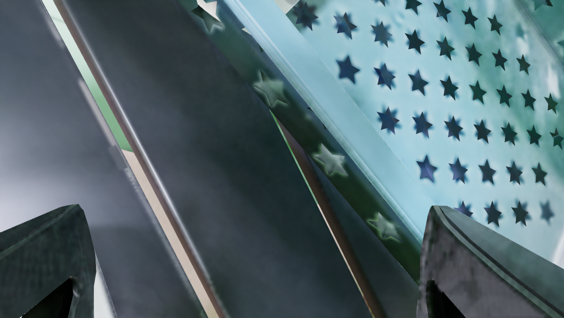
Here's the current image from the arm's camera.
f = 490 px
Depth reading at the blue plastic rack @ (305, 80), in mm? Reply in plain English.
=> The depth is 121 millimeters.
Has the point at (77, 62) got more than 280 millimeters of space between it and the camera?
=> yep
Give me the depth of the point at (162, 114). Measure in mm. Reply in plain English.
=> The depth is 184 millimeters.
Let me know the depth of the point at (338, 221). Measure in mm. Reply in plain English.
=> It's roughly 215 millimeters from the lens.
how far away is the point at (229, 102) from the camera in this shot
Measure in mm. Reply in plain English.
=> Roughly 200 millimeters from the viewpoint.
